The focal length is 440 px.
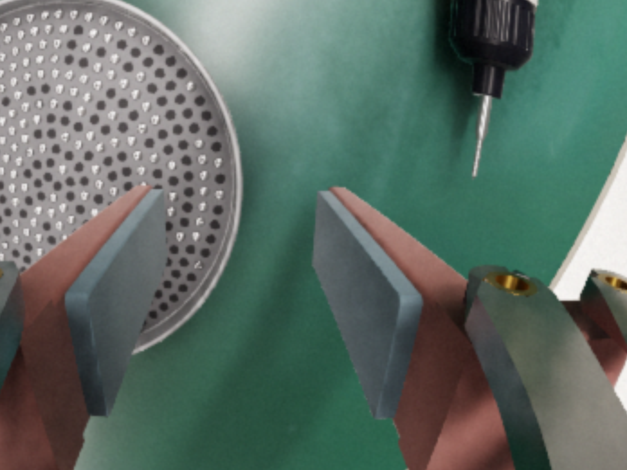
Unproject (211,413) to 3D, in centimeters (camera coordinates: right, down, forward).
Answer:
(-3.9, 7.1, 16.0)

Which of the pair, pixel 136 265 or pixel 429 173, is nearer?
pixel 136 265

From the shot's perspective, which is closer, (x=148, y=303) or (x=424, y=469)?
(x=424, y=469)

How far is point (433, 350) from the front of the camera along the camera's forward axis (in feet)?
0.158

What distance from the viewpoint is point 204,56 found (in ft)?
0.393

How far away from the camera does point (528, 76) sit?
13.9 cm

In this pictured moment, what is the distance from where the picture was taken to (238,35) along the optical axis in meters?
0.120

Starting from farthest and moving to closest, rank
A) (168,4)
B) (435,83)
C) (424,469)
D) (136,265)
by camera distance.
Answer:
(435,83), (168,4), (136,265), (424,469)

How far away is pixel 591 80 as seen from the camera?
0.144 m

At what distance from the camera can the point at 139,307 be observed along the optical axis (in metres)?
0.073

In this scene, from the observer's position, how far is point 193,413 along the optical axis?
158mm

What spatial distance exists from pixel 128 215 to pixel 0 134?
2.63 inches

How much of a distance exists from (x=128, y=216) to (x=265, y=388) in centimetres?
10.6

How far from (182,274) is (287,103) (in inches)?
2.40

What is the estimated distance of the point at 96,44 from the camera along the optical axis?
10.2cm

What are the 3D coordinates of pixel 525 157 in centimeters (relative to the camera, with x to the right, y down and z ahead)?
(7.9, -2.9, 14.9)

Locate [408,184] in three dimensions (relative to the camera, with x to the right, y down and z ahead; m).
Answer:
(0.032, -0.017, 0.144)

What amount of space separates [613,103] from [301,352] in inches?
6.45

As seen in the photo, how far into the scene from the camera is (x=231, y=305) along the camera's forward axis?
0.146 meters

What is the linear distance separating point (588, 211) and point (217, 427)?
0.179m

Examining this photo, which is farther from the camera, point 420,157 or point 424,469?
point 420,157

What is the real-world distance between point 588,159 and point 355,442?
155mm

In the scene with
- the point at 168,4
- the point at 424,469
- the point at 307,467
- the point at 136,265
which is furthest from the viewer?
the point at 307,467
